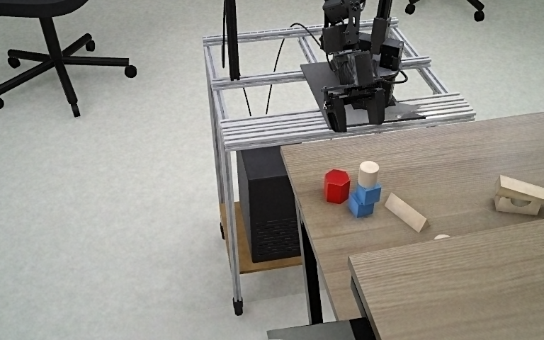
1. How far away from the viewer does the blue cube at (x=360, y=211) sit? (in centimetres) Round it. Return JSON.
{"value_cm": 89}
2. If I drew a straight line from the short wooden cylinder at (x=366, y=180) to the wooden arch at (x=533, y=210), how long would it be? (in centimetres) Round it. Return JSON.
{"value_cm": 27}
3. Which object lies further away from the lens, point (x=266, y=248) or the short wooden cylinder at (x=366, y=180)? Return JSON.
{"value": "point (x=266, y=248)"}
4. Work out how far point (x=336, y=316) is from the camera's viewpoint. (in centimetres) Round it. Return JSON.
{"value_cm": 76}
